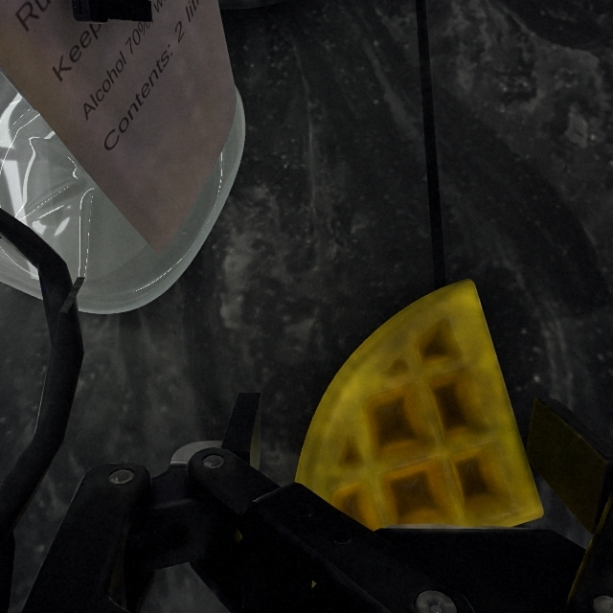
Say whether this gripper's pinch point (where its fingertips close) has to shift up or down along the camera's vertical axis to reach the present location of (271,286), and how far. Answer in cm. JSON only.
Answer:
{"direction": "up", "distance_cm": 4.2}

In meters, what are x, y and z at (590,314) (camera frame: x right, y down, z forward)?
(0.114, 0.003, 0.201)

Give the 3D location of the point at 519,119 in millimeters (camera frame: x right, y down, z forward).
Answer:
(94, -83, 220)

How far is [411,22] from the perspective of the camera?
230 mm

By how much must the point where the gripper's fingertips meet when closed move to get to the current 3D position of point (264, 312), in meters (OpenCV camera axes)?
(-0.045, -0.031, 0.028)

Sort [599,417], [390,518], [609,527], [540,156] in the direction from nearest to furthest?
[609,527]
[390,518]
[599,417]
[540,156]

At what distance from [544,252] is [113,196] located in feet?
0.55

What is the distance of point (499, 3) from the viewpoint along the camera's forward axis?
23.3 cm

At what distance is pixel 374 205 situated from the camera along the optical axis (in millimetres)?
210

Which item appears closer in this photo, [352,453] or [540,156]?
[352,453]

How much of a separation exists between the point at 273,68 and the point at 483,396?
0.547 ft

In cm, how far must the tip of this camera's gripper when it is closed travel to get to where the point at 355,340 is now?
3.4

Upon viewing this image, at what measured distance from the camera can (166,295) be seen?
20.1 cm

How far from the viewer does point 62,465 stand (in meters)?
0.19

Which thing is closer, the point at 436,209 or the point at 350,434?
the point at 350,434

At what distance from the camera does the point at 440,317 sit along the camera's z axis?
0.16m

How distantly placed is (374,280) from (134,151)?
0.11m

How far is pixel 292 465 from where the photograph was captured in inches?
7.36

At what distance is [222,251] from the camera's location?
0.673 ft

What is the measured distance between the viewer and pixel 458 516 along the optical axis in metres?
0.15

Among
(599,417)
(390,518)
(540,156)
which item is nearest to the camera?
(390,518)

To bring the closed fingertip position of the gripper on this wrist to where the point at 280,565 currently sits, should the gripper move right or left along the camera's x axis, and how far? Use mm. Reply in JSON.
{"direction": "left", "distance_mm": 34}

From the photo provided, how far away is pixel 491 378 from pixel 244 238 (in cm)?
11.0

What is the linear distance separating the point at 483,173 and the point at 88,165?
0.17 metres

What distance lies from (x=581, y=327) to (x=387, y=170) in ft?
0.33

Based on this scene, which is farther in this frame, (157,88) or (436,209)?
(436,209)

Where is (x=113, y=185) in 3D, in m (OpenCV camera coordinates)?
(-0.046, -0.029, 0.119)
